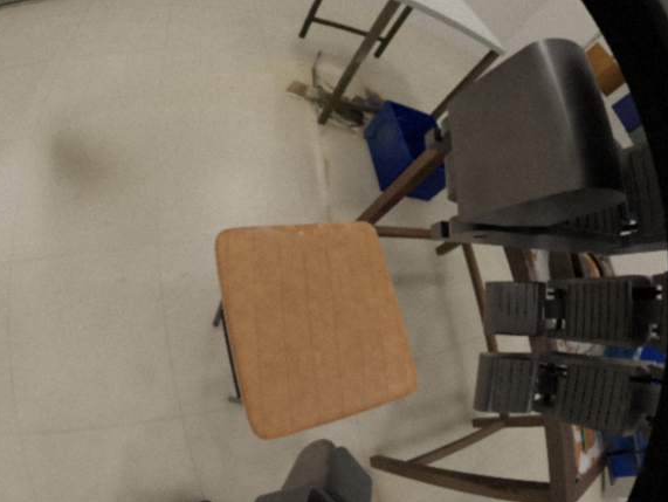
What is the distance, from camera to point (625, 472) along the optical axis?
1.404 feet

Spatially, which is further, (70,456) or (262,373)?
(70,456)

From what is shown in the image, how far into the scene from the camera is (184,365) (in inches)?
37.75

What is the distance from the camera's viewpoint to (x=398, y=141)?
1.481 m

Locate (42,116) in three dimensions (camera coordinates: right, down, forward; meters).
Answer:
(-1.316, -0.658, 1.036)

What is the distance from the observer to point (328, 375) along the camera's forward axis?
1.685 ft

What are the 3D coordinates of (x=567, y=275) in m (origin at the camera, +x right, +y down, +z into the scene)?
(0.477, 0.040, 0.566)

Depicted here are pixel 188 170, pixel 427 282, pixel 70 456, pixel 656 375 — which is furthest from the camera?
pixel 427 282

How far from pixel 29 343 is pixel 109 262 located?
0.411m

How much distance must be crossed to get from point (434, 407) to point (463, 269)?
0.730 m

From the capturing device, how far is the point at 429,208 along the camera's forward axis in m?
1.724

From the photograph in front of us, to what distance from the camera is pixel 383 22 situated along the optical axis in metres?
1.109

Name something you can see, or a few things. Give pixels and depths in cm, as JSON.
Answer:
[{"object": "stool", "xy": [349, 346], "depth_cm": 54.8}]

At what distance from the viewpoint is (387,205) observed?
3.378 ft

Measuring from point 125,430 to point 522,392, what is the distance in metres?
1.112

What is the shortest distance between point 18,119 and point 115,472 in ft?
5.096

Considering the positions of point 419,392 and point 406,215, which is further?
point 406,215

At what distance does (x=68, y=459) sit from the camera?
661 mm
